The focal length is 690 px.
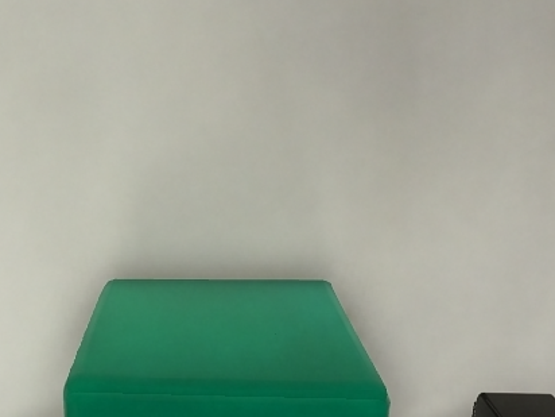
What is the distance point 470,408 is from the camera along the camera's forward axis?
0.097 m

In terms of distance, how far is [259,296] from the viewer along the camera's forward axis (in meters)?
0.082

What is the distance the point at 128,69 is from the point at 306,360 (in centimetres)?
4.0

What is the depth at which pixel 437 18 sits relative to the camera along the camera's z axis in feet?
0.275

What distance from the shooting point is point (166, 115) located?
83mm

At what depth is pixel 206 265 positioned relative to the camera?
88 millimetres

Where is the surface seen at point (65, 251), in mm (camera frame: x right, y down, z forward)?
(-27, 5, 85)

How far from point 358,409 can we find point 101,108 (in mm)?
46

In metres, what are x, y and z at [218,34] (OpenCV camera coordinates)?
(-0.007, -0.020, 0.081)

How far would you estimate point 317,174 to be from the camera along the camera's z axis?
0.284 ft

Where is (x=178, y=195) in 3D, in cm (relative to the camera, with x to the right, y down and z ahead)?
(-1.2, -0.2, 8.5)

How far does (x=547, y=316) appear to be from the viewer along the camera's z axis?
95mm

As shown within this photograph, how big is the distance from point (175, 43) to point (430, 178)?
35 mm

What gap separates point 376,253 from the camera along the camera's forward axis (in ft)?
0.295

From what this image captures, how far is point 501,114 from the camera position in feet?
0.287

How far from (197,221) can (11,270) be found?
25 millimetres
